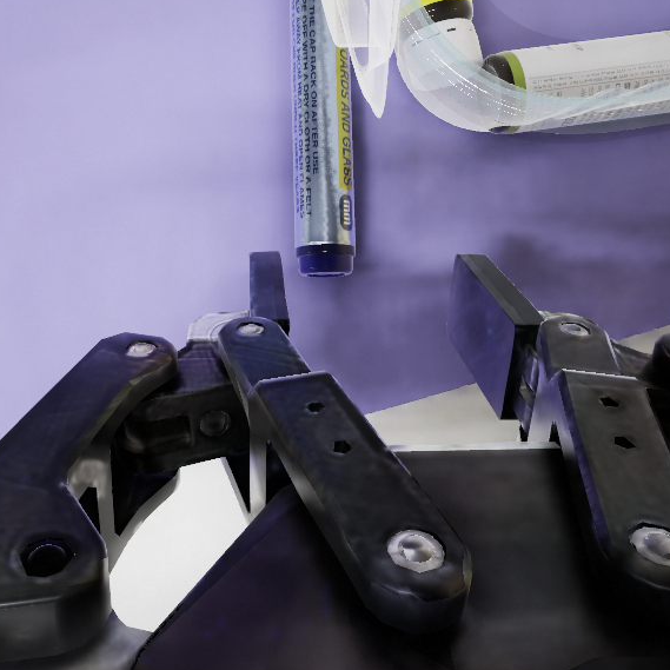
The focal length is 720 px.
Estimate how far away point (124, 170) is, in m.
0.219
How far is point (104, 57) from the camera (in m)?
0.224
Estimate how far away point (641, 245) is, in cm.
22.3
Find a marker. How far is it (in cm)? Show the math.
Location: (323, 140)
Endpoints: (292, 117), (351, 116)
Apparent size = √((351 - 292)² + (117 - 116)²) = 59 px
Physical size ≈ 1.7 cm
Depth = focal length · physical size / apparent size = 720 · 1.7 / 59 = 20.7 cm
